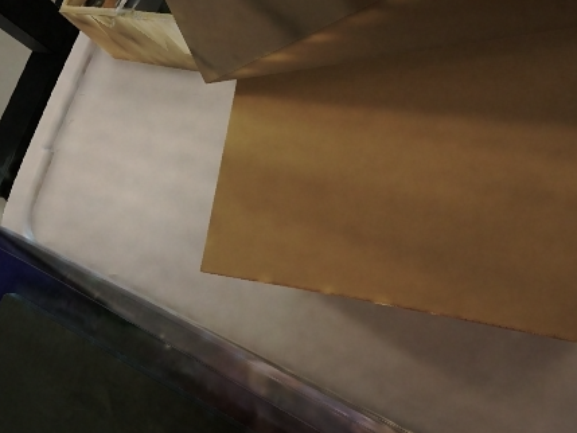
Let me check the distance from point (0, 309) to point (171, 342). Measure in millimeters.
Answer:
That's roughly 125 mm.
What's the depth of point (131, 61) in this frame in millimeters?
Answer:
Its depth is about 309 mm.
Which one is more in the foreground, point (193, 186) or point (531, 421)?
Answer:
Point (531, 421) sits closer.
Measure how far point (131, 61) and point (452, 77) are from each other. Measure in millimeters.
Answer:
Roughly 276 mm.
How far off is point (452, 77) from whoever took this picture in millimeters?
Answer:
I'd estimate 122 mm.
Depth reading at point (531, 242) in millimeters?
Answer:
It's about 106 mm away.
